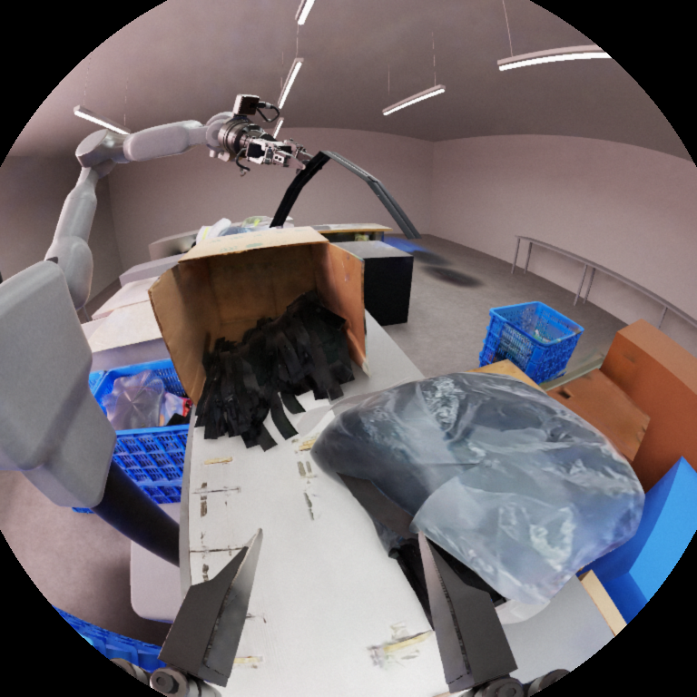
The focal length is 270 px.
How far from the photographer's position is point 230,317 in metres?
0.93

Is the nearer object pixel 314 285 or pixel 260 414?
pixel 260 414

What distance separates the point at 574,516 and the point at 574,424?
193 millimetres

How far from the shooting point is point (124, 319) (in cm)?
101.5

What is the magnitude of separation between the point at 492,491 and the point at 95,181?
38.25 inches

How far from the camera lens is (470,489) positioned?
0.868 feet

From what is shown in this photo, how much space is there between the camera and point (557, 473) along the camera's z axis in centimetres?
27.8

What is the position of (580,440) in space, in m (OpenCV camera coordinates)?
(0.388, 0.154, 0.317)

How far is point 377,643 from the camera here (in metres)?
0.20

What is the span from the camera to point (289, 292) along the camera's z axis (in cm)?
94.0

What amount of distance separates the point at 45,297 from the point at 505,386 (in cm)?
77.2

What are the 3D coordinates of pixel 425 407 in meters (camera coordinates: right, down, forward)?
(0.118, 0.090, 0.398)

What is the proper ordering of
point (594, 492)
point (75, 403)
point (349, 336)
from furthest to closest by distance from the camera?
point (349, 336) → point (75, 403) → point (594, 492)

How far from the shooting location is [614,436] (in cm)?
43.8

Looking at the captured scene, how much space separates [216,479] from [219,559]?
0.15m

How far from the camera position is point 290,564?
299 millimetres

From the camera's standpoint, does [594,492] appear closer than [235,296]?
Yes
